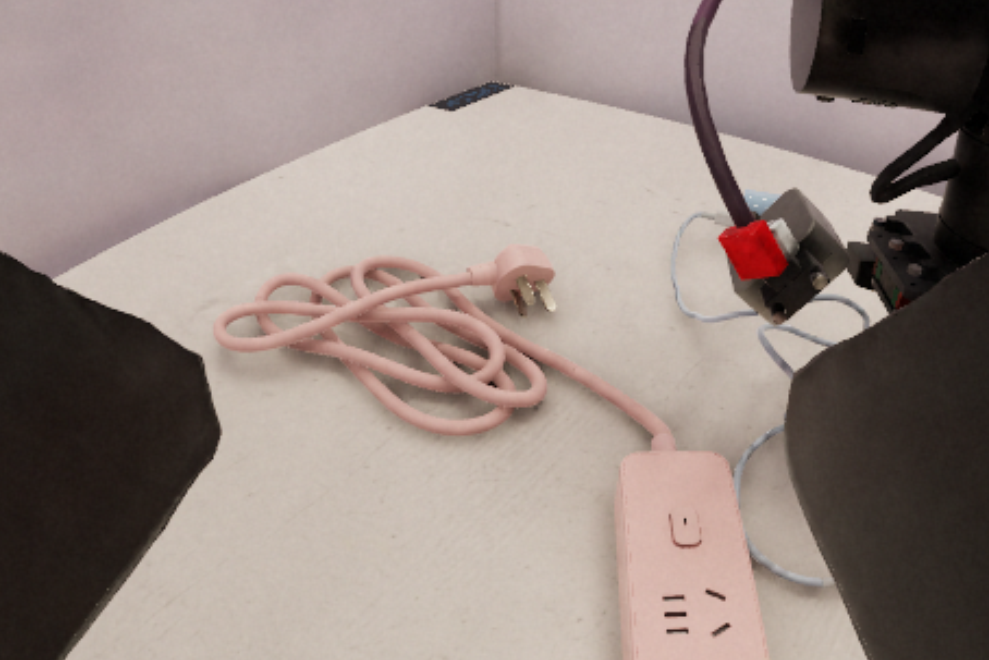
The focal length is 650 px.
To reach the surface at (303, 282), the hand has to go left.
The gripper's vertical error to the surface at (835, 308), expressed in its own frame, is 13.2 cm down.
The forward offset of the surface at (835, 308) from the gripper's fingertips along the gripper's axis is 28.6 cm.
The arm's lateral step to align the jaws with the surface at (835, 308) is 17.7 cm right.
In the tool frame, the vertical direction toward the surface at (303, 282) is down.
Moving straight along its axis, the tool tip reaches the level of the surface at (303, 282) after 27.2 cm.
